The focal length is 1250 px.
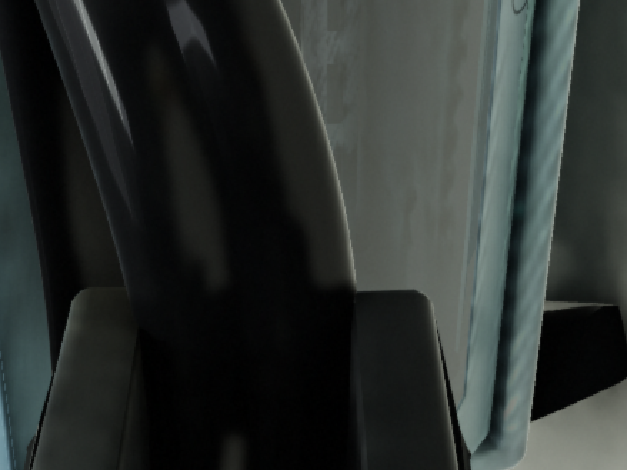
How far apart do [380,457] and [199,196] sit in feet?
0.09

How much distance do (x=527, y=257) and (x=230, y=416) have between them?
173 mm

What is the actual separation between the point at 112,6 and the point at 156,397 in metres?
0.03

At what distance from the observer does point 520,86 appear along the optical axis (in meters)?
0.25

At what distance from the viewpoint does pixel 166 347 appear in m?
0.10

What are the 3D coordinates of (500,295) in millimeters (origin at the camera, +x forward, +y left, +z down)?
(277, -41, 13)

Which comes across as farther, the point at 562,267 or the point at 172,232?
the point at 562,267

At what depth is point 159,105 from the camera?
0.10m

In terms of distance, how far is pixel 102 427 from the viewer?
93 millimetres

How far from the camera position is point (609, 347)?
306 mm

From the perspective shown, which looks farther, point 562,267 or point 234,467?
point 562,267

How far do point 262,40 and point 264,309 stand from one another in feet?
0.07

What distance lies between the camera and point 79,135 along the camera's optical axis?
0.12 m

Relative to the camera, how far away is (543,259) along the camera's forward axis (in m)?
0.28

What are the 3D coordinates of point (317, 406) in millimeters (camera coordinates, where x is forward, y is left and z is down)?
(110, 0, 15)

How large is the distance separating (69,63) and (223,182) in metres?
0.02

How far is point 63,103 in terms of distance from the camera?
4.42 inches

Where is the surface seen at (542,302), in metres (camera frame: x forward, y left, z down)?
(0.282, -0.051, 0.015)

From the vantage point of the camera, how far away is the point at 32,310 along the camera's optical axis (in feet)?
0.45

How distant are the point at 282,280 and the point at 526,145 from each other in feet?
0.54
